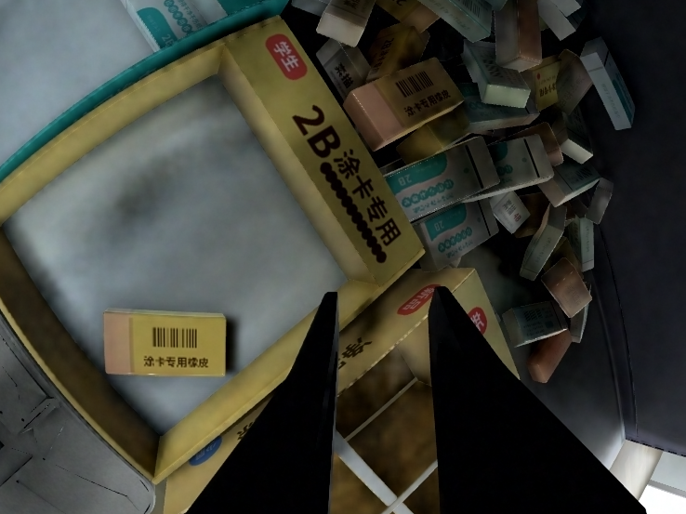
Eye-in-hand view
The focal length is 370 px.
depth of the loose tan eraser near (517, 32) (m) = 0.142
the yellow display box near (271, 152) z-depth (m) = 0.154
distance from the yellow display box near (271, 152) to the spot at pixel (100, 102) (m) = 0.077
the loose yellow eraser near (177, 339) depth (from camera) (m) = 0.135
